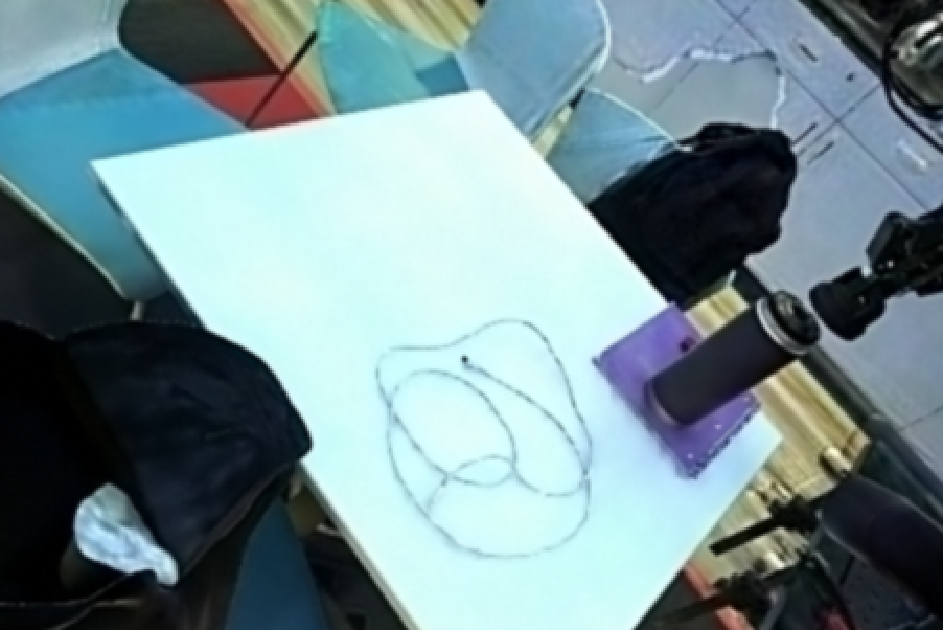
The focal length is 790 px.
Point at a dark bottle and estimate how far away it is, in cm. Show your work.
Position in the image: (747, 338)
Endpoints: (652, 413), (779, 328)
Apparent size = √((779 - 652)² + (413 - 328)²) = 153 px
True size ≈ 20.5 cm
Depth = focal length × true size / apparent size = 790 × 20.5 / 153 = 105.8 cm
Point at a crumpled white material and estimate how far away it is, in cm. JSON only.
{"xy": [88, 557], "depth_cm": 58.4}
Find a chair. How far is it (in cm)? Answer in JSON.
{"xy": [57, 5], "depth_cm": 124.9}
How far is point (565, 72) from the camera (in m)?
1.707
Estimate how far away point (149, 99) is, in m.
1.367
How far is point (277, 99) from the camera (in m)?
2.335
